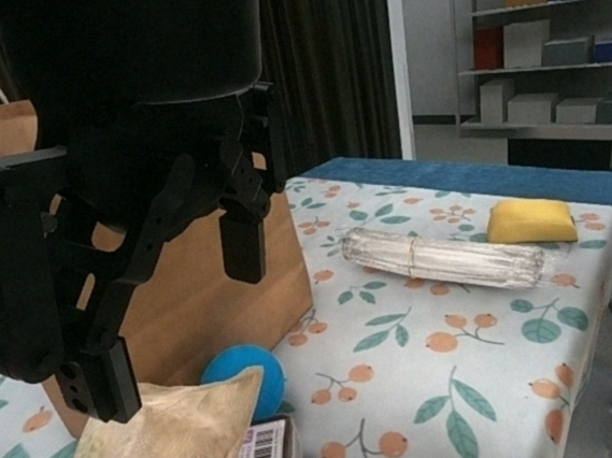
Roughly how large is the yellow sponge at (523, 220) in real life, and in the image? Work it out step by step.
True size ≈ 10.7 cm
Endpoints: (488, 222), (574, 219)
Size in pixels = √((574 - 488)² + (222 - 219)²) = 86 px
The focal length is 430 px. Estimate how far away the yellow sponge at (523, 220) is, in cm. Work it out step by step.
Depth = focal length · true size / size in pixels = 430 · 10.7 / 86 = 53.5 cm
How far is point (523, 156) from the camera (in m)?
2.00
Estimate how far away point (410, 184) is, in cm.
77.4
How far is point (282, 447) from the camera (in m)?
0.27
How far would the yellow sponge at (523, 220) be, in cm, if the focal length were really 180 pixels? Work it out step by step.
Depth = focal length · true size / size in pixels = 180 · 10.7 / 86 = 22.4 cm
